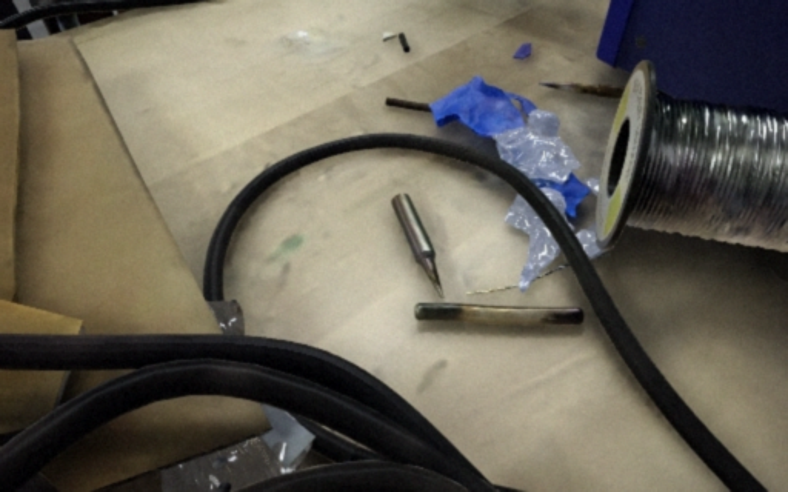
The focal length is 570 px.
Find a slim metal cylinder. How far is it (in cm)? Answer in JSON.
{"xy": [444, 315], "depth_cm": 15.9}
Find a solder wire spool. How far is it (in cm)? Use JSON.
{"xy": [685, 157], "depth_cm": 14.7}
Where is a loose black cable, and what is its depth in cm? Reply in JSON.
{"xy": [714, 458], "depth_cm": 13.2}
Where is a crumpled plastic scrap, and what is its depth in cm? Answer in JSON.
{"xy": [516, 140], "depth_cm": 20.3}
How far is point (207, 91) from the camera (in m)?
0.244
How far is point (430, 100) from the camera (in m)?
0.238
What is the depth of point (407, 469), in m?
0.091
